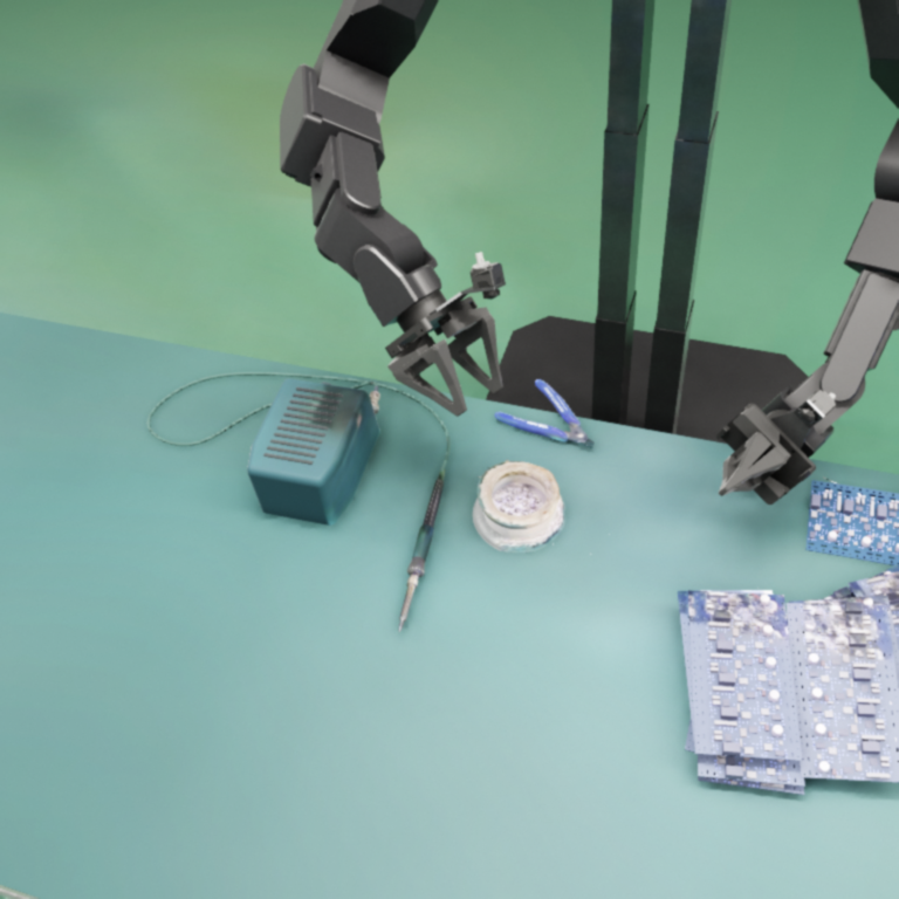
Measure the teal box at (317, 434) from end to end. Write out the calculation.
Real size ≈ 17.9 cm
Edge pixels: (283, 517), (337, 386)
Apparent size = √((337 − 283)² + (517 − 386)²) = 142 px
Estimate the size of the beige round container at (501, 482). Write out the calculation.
Real size ≈ 9.8 cm
Edge pixels: (477, 499), (559, 499)
Apparent size = 559 − 477 = 82 px
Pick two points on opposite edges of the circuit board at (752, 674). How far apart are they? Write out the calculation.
Real size ≈ 10.3 cm
Edge pixels: (691, 677), (792, 673)
Apparent size = √((792 − 691)² + (677 − 673)²) = 101 px
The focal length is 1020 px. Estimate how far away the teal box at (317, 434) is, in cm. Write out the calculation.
Depth = focal length × real size ÷ apparent size = 1020 × 17.9 ÷ 142 = 128.6 cm
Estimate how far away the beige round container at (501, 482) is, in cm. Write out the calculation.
Depth = focal length × real size ÷ apparent size = 1020 × 9.8 ÷ 82 = 121.9 cm
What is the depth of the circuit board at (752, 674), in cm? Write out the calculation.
Depth = focal length × real size ÷ apparent size = 1020 × 10.3 ÷ 101 = 104.0 cm
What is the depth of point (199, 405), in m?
1.430
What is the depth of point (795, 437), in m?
1.134
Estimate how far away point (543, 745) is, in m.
1.081
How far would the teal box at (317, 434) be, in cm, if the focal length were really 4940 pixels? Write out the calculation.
Depth = focal length × real size ÷ apparent size = 4940 × 17.9 ÷ 142 = 622.7 cm
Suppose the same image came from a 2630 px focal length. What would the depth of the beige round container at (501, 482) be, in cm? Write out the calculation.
Depth = focal length × real size ÷ apparent size = 2630 × 9.8 ÷ 82 = 314.3 cm
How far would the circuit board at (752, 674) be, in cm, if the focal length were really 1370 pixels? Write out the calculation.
Depth = focal length × real size ÷ apparent size = 1370 × 10.3 ÷ 101 = 139.7 cm
